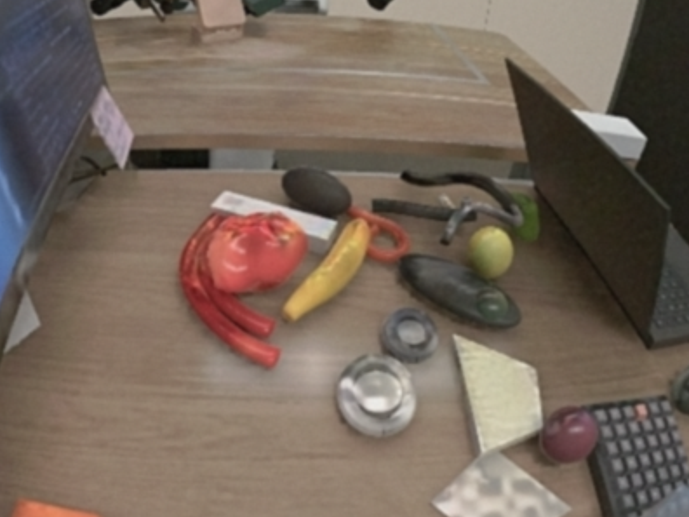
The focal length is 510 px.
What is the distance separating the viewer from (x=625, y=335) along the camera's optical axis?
0.516m

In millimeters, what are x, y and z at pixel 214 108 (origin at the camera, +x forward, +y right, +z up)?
(736, -196, 230)

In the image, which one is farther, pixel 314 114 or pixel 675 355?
pixel 314 114

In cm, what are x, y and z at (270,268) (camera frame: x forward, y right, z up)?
(46.9, -6.9, -1.0)

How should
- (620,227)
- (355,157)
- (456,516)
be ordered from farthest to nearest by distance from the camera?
1. (355,157)
2. (620,227)
3. (456,516)

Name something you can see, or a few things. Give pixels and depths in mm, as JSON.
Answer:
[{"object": "dark laptop", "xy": [649, 270], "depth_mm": 430}, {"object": "pale yellow wedge", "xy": [512, 399], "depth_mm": 425}, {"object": "beige-pink box", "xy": [225, 9], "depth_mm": 964}]

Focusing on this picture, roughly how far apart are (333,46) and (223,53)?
238 mm

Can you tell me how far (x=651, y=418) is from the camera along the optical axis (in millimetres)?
411

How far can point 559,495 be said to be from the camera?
1.207ft

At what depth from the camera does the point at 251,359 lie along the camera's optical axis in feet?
1.465

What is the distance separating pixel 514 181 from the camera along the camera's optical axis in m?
0.744

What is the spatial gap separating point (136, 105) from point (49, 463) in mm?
581

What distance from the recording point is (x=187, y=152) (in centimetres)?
173.1

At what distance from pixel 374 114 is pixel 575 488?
23.37 inches

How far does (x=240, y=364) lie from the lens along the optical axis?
1.446 ft

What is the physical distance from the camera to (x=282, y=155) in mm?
2361

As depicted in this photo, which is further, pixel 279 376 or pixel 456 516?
pixel 279 376

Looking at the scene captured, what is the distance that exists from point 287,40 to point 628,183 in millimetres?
836
